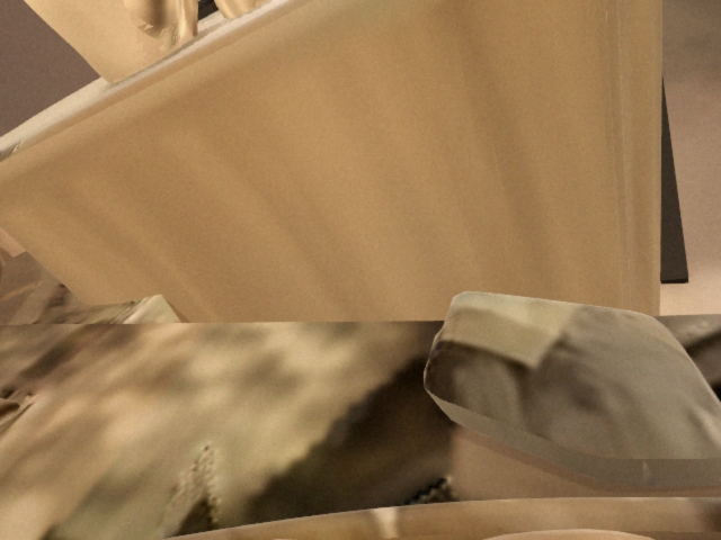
The point at (283, 536) and the point at (660, 335): which is further from the camera?
Answer: The point at (660, 335) is farther.
In this picture, how far from the camera is the flat rounded block at (522, 383)? Report lengths in metres.
Answer: It's 0.135 m away.
Give me the range from the camera to the point at (631, 448). Report lengths in metres.
Answer: It's about 0.120 m away.
Is the point at (454, 336) nearer to the point the photo was taken from than the point at (330, 524)? True or false?
Answer: False.
